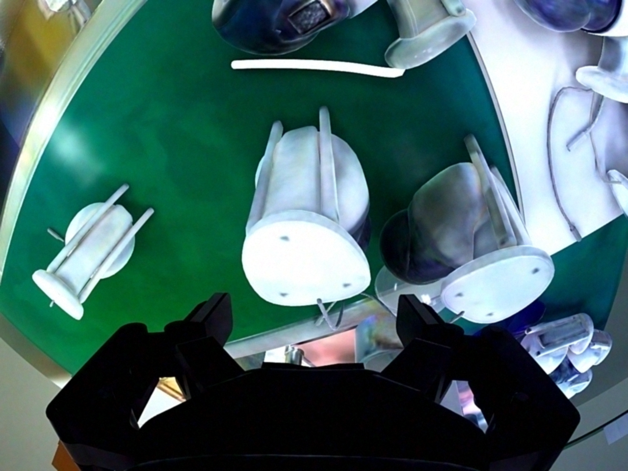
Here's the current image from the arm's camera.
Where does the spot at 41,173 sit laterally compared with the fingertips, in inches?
Left by 15.7 inches

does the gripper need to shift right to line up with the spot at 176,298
No

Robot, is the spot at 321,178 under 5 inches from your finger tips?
Yes

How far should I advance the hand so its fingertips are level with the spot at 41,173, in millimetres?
~159 millimetres

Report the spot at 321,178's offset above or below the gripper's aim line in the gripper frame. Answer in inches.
Up by 2.6 inches

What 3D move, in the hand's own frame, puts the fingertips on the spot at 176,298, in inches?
Left by 8.4 inches, then down by 4.1 inches, then forward by 9.8 inches

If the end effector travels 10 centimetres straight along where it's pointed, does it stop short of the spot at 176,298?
Yes

